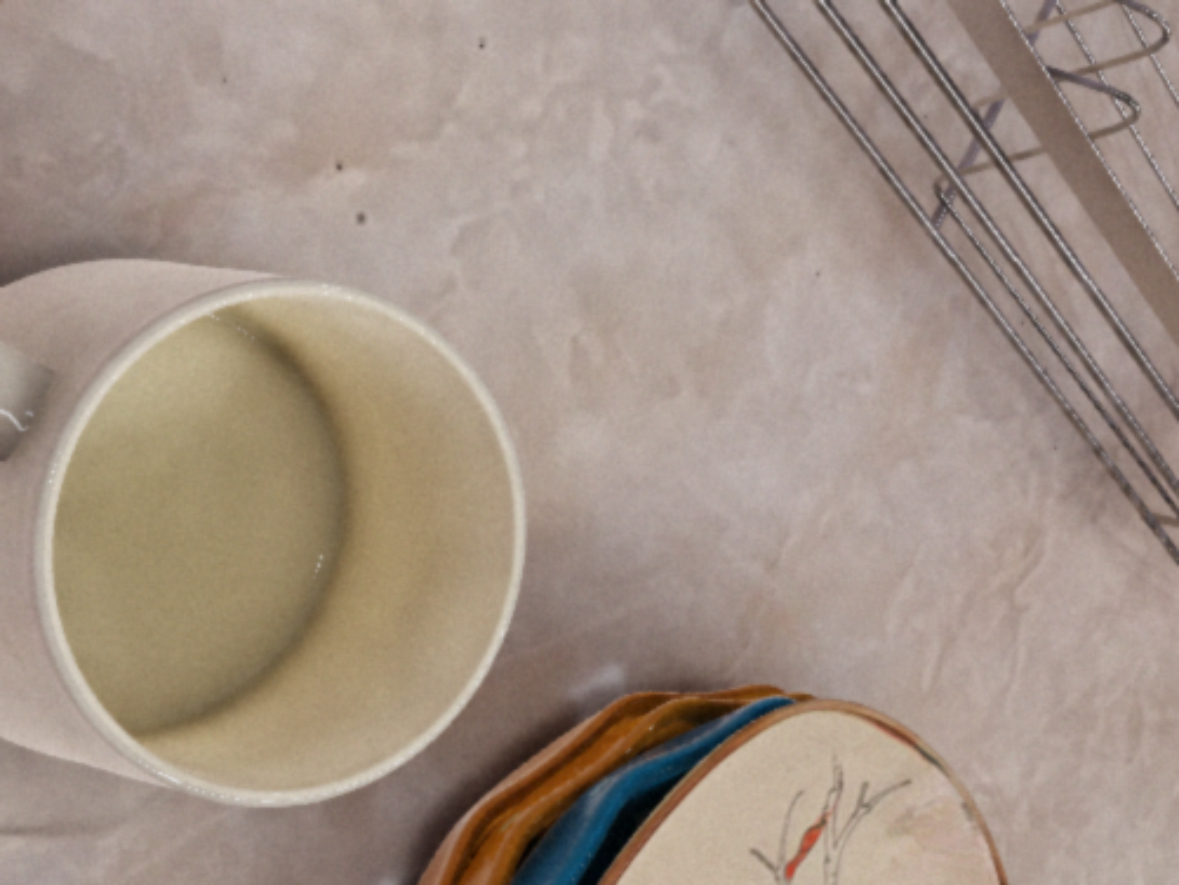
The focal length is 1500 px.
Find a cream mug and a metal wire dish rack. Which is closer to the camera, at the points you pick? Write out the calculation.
Cream mug: pixel (283, 542), depth ≈ 33.8 cm
Metal wire dish rack: pixel (1170, 297), depth ≈ 39.5 cm
Compare the depths: 33.8 < 39.5
Closer: cream mug
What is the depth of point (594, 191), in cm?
40.1
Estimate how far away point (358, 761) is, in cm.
27.1
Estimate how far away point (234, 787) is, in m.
0.25
